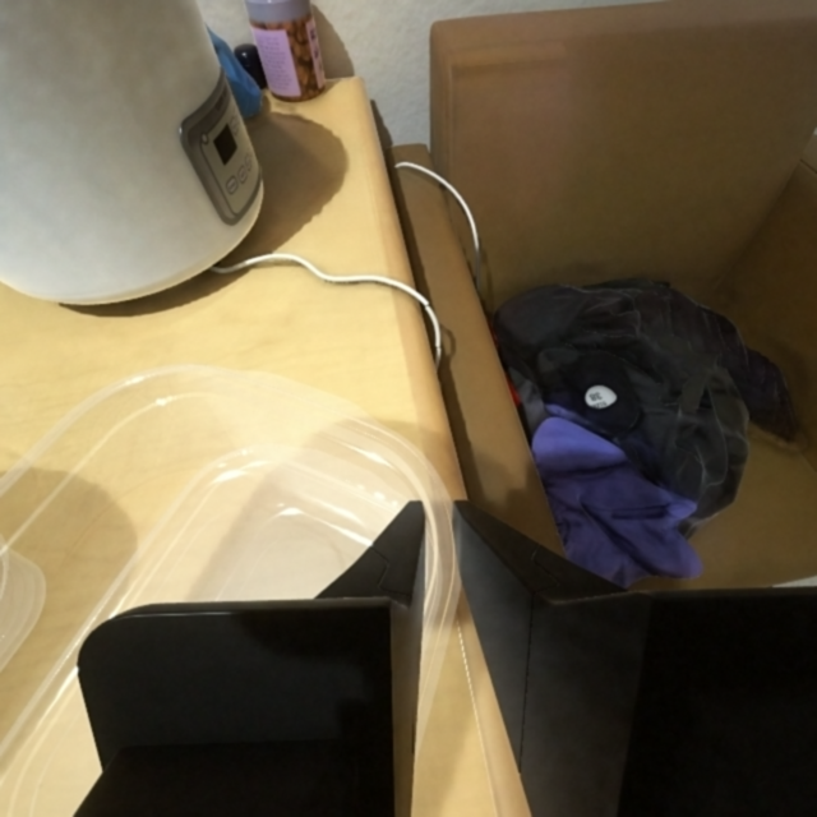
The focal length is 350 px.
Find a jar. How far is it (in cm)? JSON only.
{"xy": [277, 38], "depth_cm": 45.3}
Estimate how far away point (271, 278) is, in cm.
34.3
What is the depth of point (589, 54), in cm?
43.6
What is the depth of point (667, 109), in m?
0.480
